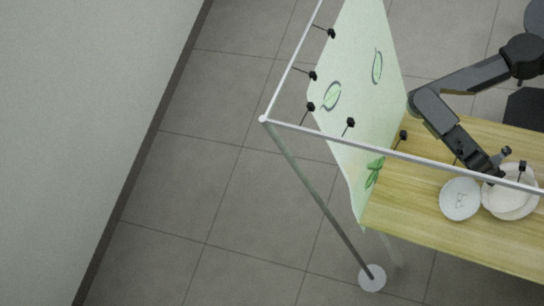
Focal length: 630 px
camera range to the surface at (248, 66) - 3.86m
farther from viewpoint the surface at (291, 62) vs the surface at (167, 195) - The surface at (167, 195)
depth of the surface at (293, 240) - 3.28m
